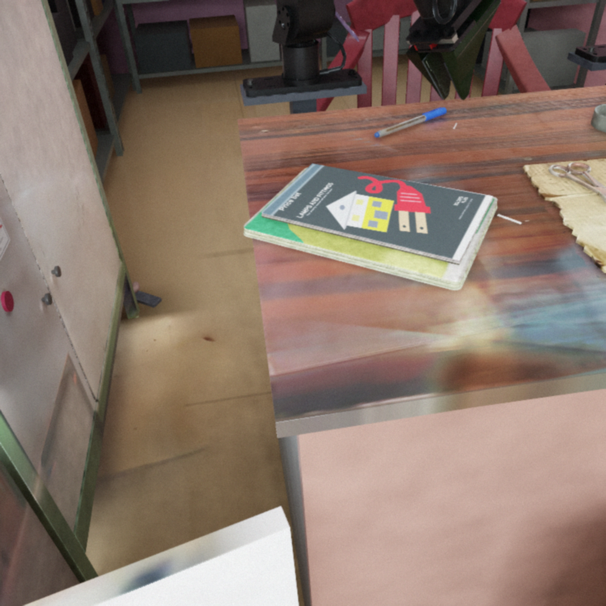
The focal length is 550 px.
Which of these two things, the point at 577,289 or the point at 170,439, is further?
the point at 170,439

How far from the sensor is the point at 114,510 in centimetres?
120.8

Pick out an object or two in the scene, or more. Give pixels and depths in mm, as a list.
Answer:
- dark grey booklet (392, 223): 567 mm
- green catalogue booklet (328, 245): 552 mm
- silver scissors (599, 189): 618 mm

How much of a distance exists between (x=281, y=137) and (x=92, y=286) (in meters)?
0.68

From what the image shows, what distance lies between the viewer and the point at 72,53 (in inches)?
85.69

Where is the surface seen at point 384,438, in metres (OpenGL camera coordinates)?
(0.064, -0.107, -0.432)

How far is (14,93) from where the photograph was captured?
3.108 ft

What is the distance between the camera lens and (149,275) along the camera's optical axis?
190.6cm

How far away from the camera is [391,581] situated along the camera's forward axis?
0.59m

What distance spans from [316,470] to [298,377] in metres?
0.08

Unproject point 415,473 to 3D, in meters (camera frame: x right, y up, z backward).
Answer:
(0.096, -0.147, -0.470)

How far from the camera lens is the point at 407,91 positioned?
59.26 inches

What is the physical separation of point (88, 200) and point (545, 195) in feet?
3.54

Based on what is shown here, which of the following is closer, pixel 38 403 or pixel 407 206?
pixel 407 206

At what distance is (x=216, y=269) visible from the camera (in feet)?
6.29

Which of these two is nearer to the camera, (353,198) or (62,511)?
(353,198)

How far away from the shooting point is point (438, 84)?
2.453ft

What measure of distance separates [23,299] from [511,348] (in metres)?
0.74
